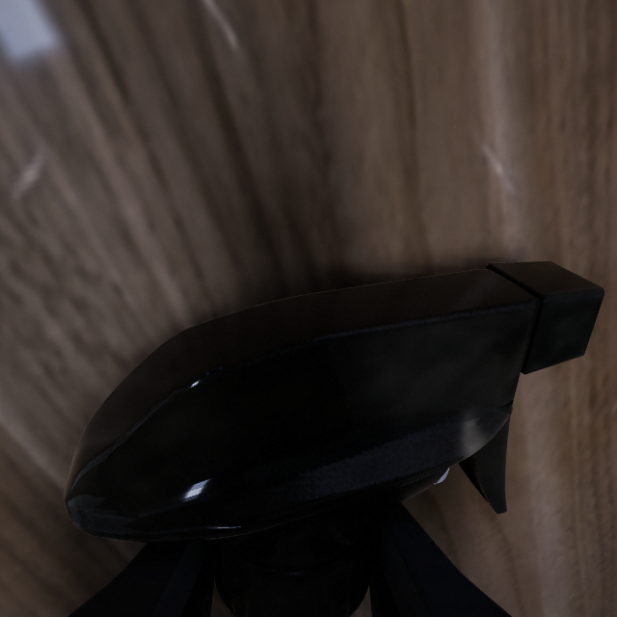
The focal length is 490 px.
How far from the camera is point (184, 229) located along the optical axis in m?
0.085

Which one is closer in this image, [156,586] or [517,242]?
[156,586]

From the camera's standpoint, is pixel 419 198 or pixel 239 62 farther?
pixel 419 198

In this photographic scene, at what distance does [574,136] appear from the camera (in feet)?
0.331

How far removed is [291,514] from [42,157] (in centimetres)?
6.4

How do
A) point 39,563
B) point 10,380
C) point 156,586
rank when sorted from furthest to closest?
point 39,563 > point 10,380 > point 156,586

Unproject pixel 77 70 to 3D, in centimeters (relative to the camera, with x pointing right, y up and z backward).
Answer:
(-3.3, 3.4, -7.0)

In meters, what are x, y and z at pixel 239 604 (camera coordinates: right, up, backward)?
(-0.012, -0.053, -0.088)

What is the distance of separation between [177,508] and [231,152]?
5.6cm

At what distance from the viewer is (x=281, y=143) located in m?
0.083

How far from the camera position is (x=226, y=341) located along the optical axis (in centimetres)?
7.1

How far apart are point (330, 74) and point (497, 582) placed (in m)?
0.178

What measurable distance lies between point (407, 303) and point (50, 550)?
94mm

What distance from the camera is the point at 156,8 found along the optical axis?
0.229 feet

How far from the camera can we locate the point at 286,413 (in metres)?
0.072

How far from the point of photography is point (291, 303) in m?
0.079

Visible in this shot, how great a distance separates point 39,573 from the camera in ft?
0.358
